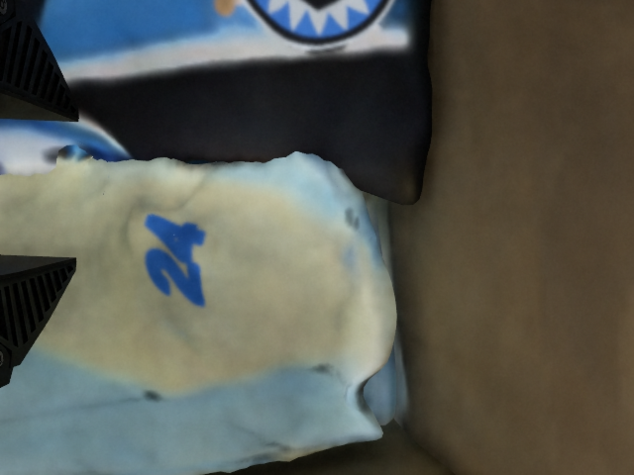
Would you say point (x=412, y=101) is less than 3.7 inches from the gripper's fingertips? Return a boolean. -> false
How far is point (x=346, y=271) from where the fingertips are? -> Looks like 4.7 inches.
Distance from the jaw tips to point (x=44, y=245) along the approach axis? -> 1.4 inches or so.
